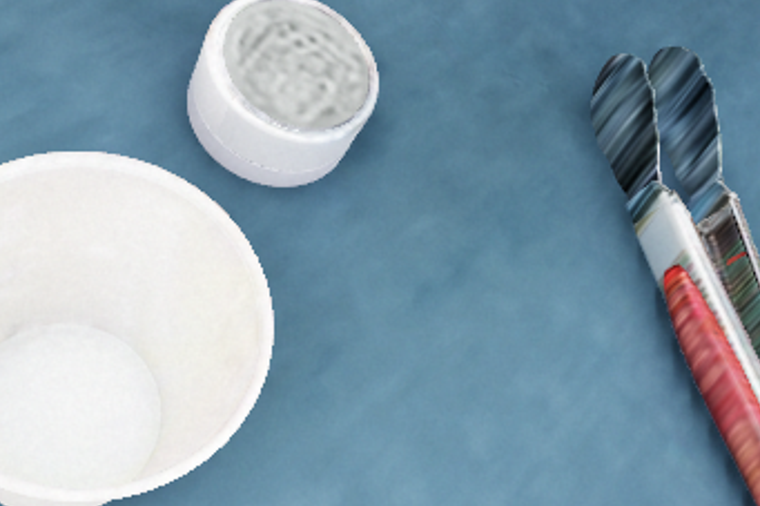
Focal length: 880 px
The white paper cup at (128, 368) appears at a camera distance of 26 cm.
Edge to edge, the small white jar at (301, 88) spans 6 cm.
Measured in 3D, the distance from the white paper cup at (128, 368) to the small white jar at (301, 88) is 11 cm.
